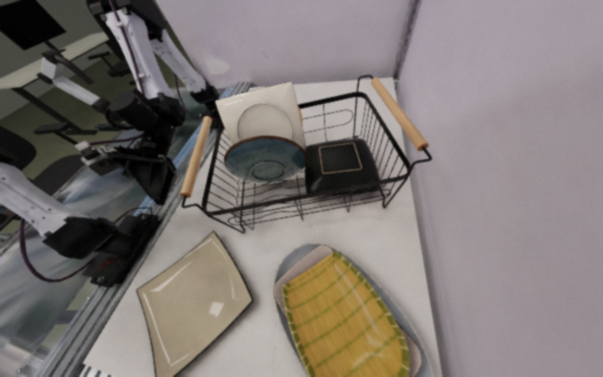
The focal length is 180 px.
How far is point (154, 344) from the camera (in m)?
0.37
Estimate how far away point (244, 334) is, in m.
0.37
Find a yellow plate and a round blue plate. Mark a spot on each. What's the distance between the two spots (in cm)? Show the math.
Yellow plate: at (343, 343), depth ≈ 31.5 cm
Round blue plate: at (241, 156), depth ≈ 41.0 cm
Difference in the image plane ≈ 40.6 cm
Depth difference = 41.0 - 31.5 = 9.5 cm
Distance = √(difference in the image plane² + depth difference²) = √(40.6² + 9.5²) = 41.7 cm
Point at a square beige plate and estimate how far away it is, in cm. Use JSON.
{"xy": [174, 319], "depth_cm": 39.6}
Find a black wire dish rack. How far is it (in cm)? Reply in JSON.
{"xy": [415, 137], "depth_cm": 32.4}
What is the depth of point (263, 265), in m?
0.44
